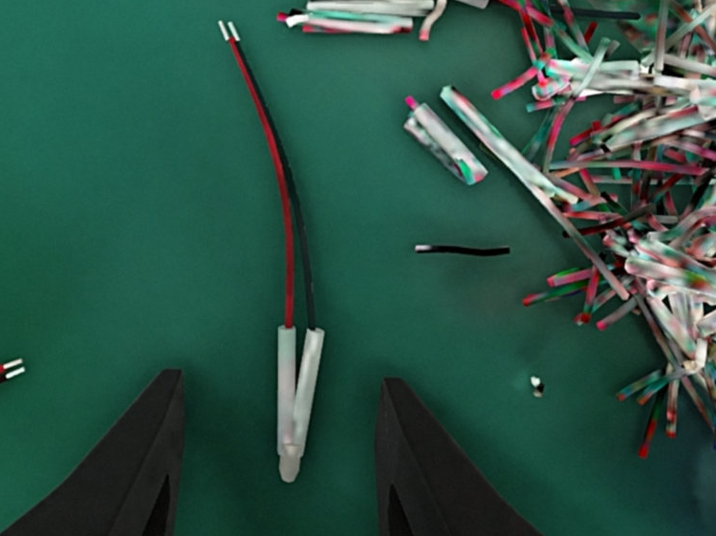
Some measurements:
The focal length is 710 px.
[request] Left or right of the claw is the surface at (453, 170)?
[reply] right
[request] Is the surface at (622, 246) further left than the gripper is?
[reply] no
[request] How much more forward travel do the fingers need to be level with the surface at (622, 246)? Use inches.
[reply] about 0.4in
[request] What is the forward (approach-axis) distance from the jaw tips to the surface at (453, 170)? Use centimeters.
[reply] about 1.7cm
